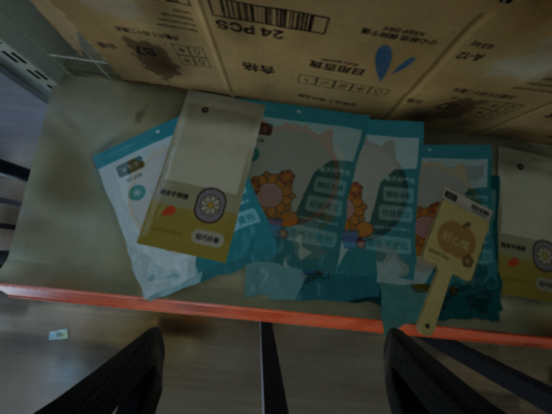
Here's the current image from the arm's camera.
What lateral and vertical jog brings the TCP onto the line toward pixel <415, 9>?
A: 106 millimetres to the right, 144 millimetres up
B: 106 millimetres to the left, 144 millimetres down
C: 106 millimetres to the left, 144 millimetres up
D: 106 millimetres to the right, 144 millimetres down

A

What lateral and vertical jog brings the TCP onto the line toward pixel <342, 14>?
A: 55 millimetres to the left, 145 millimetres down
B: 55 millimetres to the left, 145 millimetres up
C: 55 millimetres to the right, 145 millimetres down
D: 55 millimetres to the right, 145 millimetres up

D

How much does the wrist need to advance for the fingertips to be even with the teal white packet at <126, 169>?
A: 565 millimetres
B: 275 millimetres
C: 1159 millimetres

B

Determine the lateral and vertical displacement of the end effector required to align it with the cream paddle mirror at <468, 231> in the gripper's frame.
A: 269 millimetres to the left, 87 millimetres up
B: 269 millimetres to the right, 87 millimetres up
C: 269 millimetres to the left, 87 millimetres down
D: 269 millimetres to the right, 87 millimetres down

D

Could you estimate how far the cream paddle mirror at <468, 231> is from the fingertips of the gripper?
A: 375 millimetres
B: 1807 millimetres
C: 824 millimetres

A

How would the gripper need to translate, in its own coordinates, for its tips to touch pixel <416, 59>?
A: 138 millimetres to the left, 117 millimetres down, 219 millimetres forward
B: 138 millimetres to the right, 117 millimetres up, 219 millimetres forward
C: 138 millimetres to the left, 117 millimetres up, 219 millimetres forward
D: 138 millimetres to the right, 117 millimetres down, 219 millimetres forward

B

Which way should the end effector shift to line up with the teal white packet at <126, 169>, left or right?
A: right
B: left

B

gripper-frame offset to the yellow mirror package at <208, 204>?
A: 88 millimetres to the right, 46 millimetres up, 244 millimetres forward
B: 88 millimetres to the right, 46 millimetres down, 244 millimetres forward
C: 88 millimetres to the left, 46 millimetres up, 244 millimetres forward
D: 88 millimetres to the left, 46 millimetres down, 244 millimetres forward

D

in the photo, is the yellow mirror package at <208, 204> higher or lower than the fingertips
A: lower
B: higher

B

